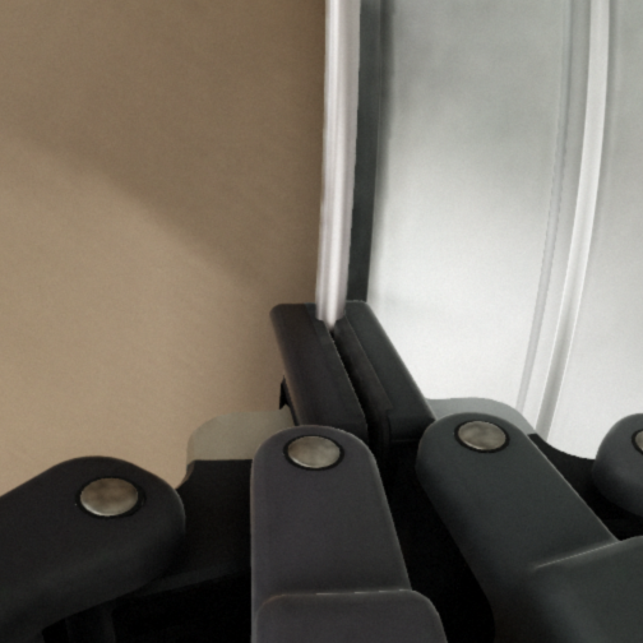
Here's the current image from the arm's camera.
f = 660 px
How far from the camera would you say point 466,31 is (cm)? about 9.5 cm
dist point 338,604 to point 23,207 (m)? about 0.112 m
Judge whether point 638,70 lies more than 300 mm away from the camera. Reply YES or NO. NO
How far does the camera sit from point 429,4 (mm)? about 92 mm
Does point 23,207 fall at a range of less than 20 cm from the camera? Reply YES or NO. YES
